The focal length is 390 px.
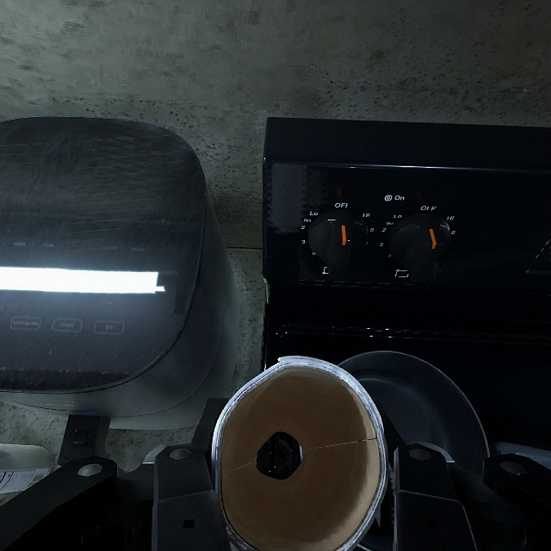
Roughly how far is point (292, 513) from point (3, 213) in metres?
0.336

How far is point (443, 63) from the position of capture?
340mm

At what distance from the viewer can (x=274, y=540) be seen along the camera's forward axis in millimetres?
105

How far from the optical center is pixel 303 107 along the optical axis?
0.389 metres

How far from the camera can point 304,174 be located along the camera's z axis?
1.026 ft

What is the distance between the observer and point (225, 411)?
0.334ft

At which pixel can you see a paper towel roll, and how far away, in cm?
(333, 418), 14.8 cm

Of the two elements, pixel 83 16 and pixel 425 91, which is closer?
pixel 83 16

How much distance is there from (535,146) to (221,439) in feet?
1.137

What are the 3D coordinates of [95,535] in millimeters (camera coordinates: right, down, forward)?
(-39, 56, 85)

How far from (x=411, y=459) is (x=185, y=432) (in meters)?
0.506

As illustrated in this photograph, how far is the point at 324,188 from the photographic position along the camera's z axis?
0.322 meters

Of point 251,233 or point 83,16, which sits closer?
point 83,16

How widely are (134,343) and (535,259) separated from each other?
0.370 m

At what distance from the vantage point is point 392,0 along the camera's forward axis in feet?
0.971

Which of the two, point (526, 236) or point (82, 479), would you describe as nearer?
point (82, 479)

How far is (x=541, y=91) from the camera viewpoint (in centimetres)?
36.1

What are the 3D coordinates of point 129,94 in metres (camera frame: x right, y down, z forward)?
(-0.143, -0.178, 0.385)
